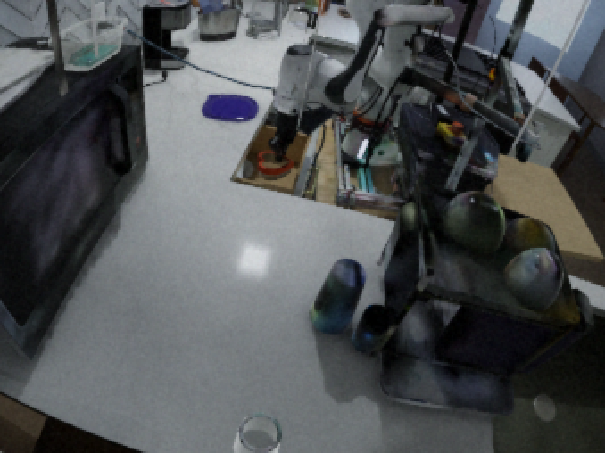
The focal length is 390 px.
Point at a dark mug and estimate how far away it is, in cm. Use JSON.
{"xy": [366, 329], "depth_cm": 63.2}
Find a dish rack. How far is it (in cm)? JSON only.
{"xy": [414, 255], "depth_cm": 62.6}
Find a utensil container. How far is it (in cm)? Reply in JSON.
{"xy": [225, 20], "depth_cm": 145.3}
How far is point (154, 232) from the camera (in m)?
0.79
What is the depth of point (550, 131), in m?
1.91
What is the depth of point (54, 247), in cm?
57.0
